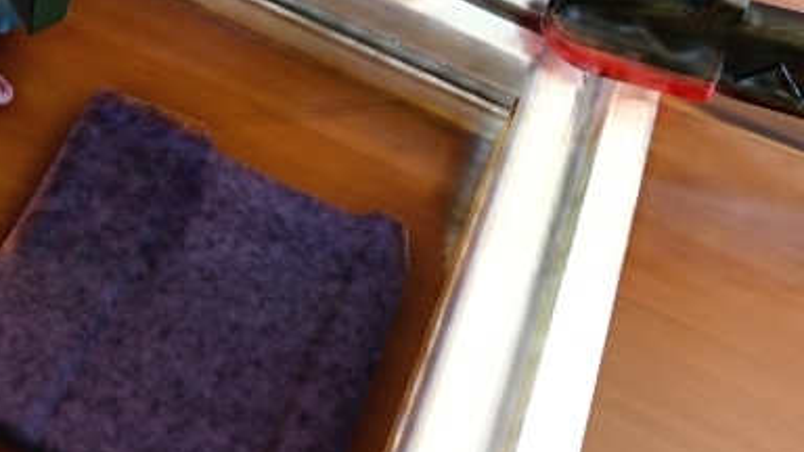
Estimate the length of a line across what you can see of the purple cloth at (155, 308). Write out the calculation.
Real size: about 10.1 cm
Edge pixels: (8, 237), (361, 407)
Size in the image = sqrt((361 - 8)^2 + (407 - 237)^2) = 392 px
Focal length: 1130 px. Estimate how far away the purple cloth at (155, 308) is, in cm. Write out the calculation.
Distance from the camera = focal length * real size / size in the image = 1130 * 10.1 / 392 = 29.1 cm
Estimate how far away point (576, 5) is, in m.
0.343
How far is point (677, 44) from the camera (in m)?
0.345
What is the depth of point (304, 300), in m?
0.306
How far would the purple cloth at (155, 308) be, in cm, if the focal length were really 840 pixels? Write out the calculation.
Distance from the camera = focal length * real size / size in the image = 840 * 10.1 / 392 = 21.6 cm
